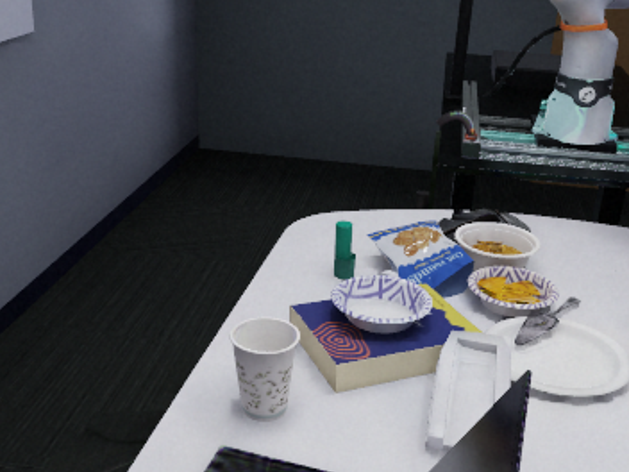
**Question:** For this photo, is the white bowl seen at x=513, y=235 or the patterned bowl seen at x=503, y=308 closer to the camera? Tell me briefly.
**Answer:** That's the patterned bowl.

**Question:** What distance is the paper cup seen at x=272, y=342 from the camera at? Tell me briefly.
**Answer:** The camera is 1.07 m from the paper cup seen at x=272, y=342.

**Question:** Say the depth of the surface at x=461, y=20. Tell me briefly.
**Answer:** That's 2.14 m.

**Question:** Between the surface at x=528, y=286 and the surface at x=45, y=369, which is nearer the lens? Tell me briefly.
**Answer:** Looks like the surface at x=528, y=286.

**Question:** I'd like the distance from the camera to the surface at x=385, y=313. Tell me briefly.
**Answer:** It's 1.23 m away.

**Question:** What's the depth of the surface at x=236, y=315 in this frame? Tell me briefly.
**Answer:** The camera is 1.29 m from the surface at x=236, y=315.

